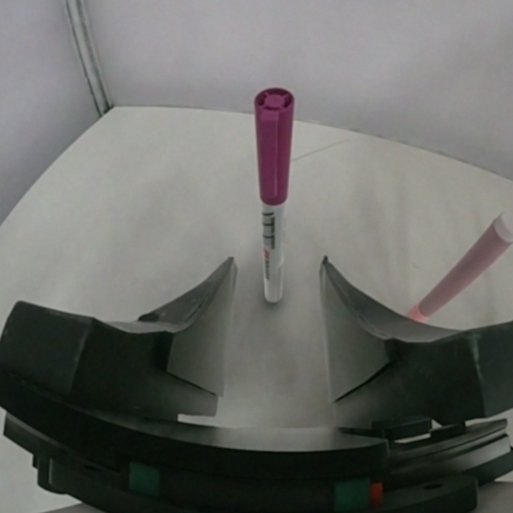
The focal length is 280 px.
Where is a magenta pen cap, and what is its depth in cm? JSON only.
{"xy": [272, 149], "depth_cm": 7.9}
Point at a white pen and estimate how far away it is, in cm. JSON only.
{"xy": [273, 217], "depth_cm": 10.9}
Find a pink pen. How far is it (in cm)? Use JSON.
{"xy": [484, 255], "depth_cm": 8.7}
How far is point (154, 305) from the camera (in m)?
0.180
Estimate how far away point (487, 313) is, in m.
0.175
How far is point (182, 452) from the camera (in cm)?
2.0
